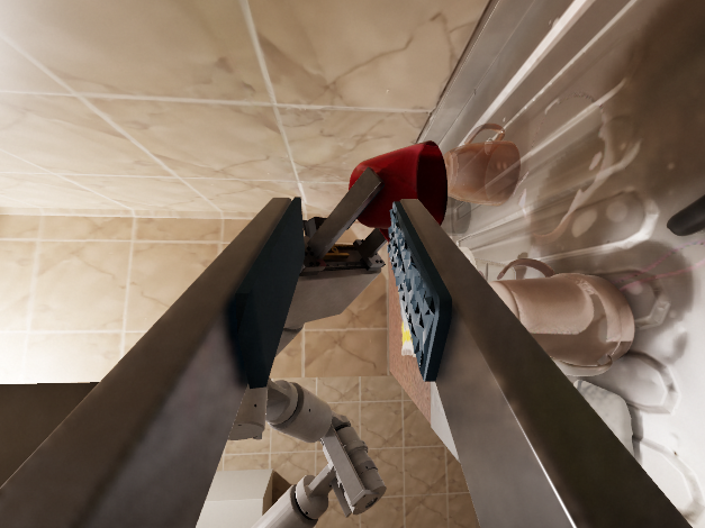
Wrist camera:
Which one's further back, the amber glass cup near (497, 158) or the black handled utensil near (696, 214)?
The amber glass cup
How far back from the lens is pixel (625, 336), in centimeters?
22.7 cm
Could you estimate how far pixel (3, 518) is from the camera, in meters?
0.020 m
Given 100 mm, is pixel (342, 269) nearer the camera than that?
No
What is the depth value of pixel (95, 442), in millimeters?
24 mm
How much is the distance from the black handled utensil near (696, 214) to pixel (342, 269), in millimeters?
259 mm
